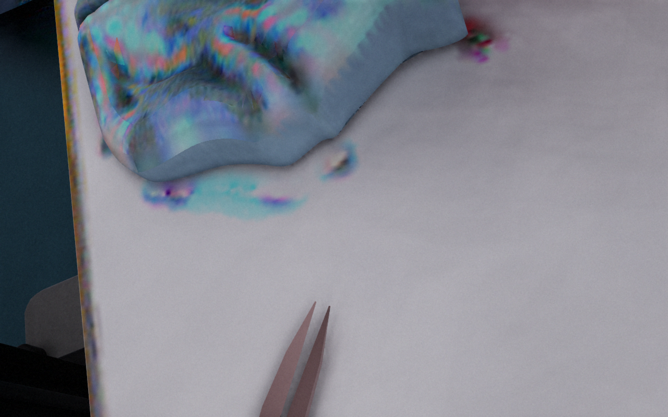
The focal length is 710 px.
The thread snips at pixel <281, 386> have a depth from the camera of 17.1 cm.
Pixel <617, 156> appears at a camera distance of 16.9 cm.
Of pixel <488, 371> and pixel <216, 68>, the one with the larger depth is pixel <216, 68>.
A straight line from pixel <216, 68> to the thread snips at pixel <281, 386> would be 8.7 cm long.
Pixel <28, 49> is at a depth of 148.8 cm.
The camera is separated from pixel <560, 276> by 16.4 cm.
From where the picture was taken, pixel <318, 125> is about 19.1 cm away.
The camera's distance to pixel <365, 194> comes out to 19.0 cm.
